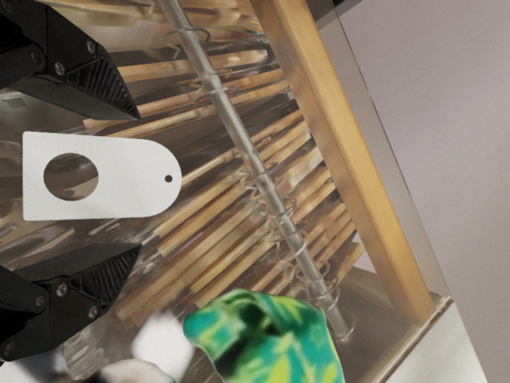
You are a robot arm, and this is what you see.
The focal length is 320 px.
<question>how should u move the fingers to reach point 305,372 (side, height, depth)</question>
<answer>Right by 0.108 m, then down by 0.120 m, then forward by 0.016 m</answer>
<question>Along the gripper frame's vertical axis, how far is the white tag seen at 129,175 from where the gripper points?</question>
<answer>Up by 0.004 m</answer>
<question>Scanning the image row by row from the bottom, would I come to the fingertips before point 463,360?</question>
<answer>No</answer>
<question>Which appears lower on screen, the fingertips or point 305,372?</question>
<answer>Point 305,372</answer>
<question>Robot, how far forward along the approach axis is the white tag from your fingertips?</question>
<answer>About 0.010 m</answer>
